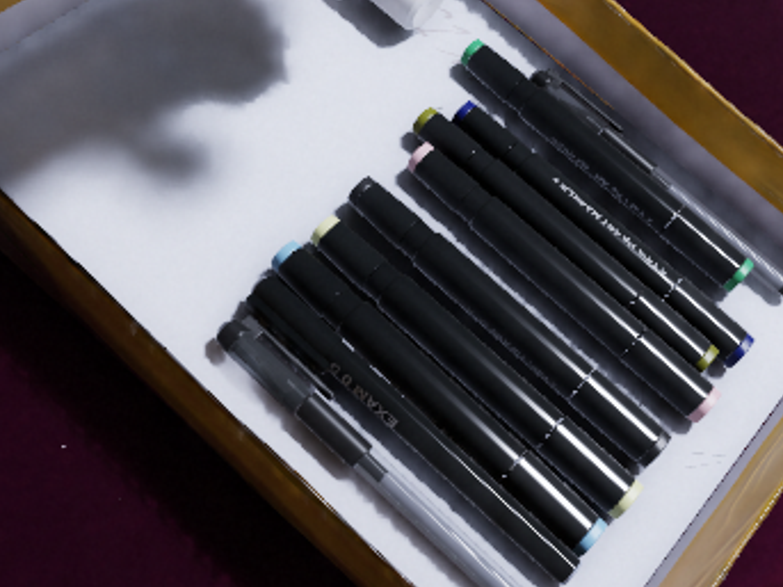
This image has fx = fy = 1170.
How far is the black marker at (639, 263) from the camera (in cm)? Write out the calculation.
True size ≈ 12.2 cm
Edges: (509, 149), (744, 355)
Size in the image = √((744 - 509)² + (355 - 149)²) = 313 px
Distance from the camera = focal length × true size / size in the image = 1170 × 12.2 / 313 = 45.6 cm
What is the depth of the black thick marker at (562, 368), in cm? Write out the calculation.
True size ≈ 12.2 cm
Edges: (408, 231), (659, 454)
Size in the image = √((659 - 408)² + (454 - 231)²) = 336 px
Distance from the camera = focal length × true size / size in the image = 1170 × 12.2 / 336 = 42.5 cm
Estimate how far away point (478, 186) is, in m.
0.457
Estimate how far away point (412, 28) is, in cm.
49.7
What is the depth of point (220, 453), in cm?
38.5
